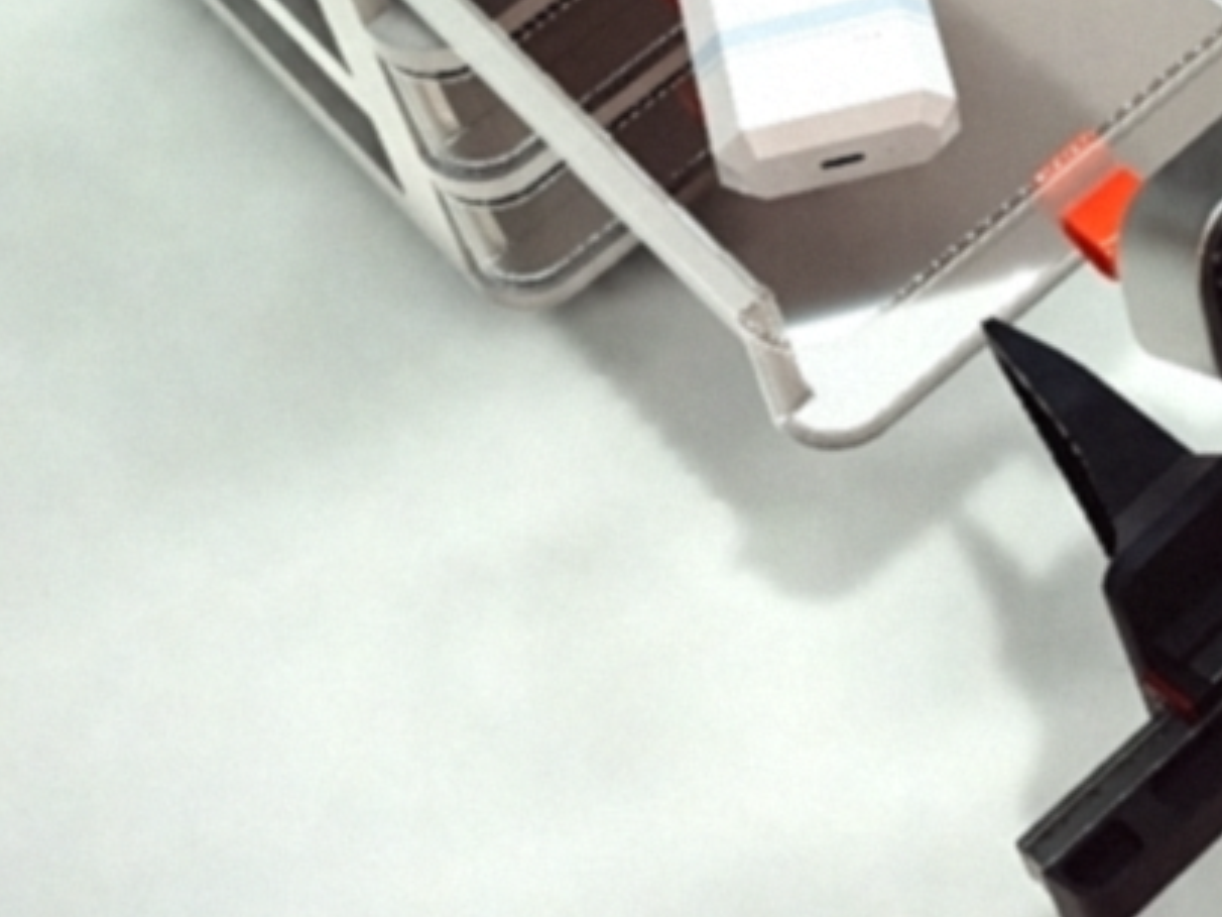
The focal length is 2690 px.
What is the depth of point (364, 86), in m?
0.579
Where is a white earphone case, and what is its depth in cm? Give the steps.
Pixel: (778, 98)
Edges: (696, 73), (934, 17)
Span in pixels = sqrt((934 - 696)**2 + (73 - 17)**2) = 244 px
True span ~ 4.5 cm
Distance from the camera = focal length * true span / span in pixels = 2690 * 4.5 / 244 = 49.6 cm
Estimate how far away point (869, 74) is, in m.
0.487
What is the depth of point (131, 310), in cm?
63.5
